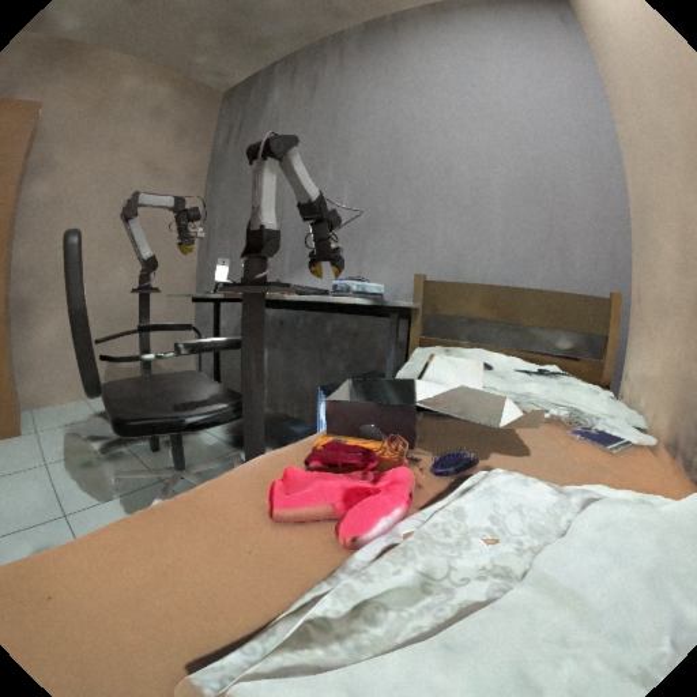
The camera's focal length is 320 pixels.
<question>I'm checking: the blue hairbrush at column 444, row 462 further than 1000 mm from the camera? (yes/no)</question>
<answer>no</answer>
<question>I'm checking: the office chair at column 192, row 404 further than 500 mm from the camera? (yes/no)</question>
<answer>yes</answer>
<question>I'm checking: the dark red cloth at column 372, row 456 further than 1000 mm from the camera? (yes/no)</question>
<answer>no</answer>
